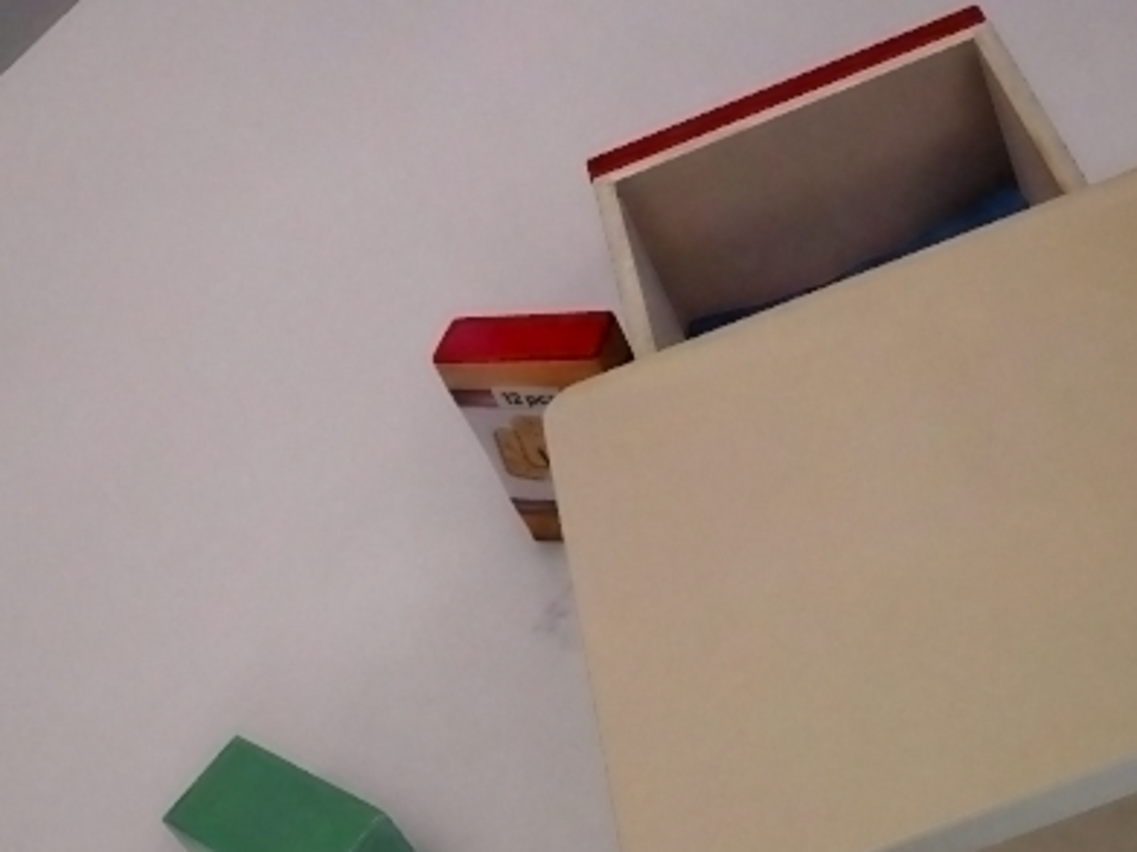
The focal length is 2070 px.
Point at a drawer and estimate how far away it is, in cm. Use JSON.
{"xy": [806, 146], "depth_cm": 55.3}
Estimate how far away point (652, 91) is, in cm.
74.8
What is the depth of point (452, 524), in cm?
61.3
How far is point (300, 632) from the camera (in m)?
0.603
